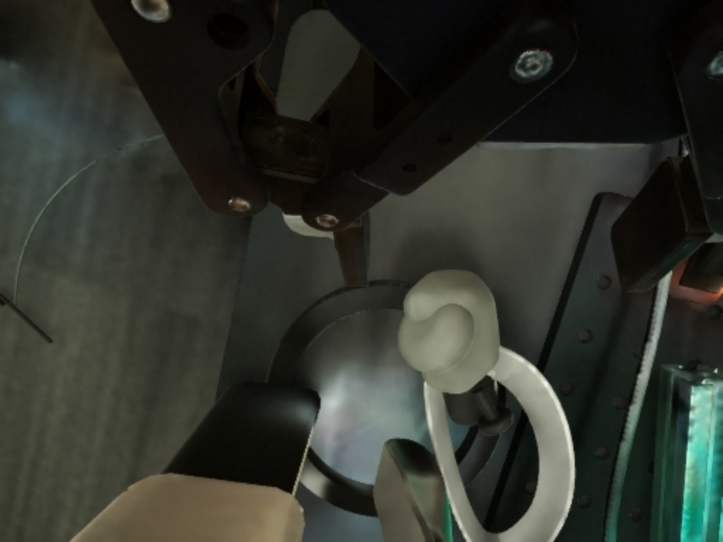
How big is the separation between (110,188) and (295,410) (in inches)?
36.14

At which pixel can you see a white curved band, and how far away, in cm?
[455, 346], 18.6 cm

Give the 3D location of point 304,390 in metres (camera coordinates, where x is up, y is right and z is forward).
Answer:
(-0.055, -0.026, 0.246)

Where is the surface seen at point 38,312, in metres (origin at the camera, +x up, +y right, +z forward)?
(-0.082, -0.633, 1.044)

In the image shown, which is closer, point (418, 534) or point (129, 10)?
point (129, 10)

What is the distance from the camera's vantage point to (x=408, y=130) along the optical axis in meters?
0.084

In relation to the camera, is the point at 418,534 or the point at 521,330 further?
the point at 521,330

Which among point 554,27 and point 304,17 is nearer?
point 554,27

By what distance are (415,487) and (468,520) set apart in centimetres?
5.8

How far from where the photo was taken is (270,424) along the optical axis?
20.9cm

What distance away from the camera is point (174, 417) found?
1066 mm

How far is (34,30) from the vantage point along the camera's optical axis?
3.150 ft

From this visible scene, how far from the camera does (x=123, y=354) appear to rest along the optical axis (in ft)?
3.444

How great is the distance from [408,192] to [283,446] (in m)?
0.128

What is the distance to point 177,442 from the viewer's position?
3.523 feet

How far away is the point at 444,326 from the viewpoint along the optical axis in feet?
0.616

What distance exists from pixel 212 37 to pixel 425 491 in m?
0.180

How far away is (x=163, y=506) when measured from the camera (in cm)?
14.0
